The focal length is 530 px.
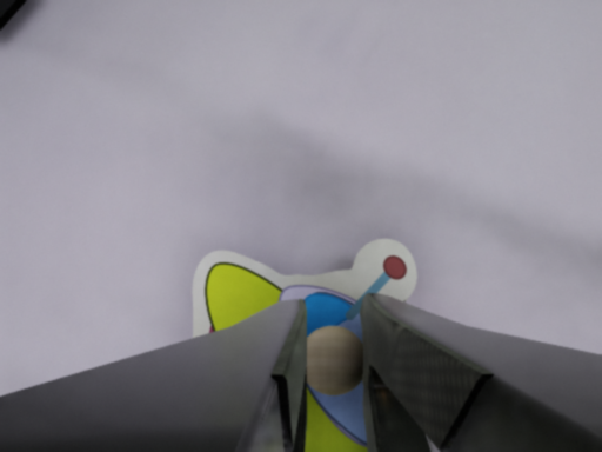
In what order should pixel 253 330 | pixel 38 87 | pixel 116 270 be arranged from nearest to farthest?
pixel 253 330, pixel 116 270, pixel 38 87

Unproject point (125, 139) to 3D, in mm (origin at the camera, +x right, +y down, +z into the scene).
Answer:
(-55, -27, 167)

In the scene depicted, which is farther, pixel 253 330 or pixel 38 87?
pixel 38 87

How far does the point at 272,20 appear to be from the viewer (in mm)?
178

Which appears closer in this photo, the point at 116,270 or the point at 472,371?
the point at 472,371

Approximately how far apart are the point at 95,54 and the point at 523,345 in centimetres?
17.0

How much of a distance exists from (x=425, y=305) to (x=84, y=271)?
0.318ft

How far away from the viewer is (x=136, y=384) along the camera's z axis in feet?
0.121

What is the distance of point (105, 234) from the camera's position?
0.516 ft

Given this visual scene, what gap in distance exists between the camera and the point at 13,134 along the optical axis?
171 millimetres

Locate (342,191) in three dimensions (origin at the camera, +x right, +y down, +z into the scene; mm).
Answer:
(12, -10, 156)

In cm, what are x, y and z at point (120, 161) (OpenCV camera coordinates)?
(-5.6, -2.0, 16.5)

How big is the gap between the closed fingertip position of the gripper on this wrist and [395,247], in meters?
0.025

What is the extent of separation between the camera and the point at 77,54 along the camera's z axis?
0.179 meters

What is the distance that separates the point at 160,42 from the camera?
17.8 cm

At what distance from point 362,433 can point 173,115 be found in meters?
0.113

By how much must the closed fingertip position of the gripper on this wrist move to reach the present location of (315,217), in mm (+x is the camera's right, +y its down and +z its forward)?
(-2, -21, 53)

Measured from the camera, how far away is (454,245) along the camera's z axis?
149 mm

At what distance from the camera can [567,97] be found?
161 millimetres

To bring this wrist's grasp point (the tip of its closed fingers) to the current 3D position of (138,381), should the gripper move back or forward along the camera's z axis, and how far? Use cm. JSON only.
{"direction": "back", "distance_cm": 6.3}

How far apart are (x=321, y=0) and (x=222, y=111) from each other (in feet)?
0.170

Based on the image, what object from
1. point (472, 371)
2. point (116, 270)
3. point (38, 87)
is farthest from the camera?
point (38, 87)

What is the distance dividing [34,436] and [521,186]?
5.86 inches

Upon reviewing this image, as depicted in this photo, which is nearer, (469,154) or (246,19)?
(469,154)

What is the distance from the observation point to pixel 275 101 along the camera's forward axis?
168 mm

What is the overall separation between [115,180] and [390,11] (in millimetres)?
104

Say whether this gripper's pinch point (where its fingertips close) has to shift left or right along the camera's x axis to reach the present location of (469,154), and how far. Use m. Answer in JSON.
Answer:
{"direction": "right", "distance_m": 0.044}
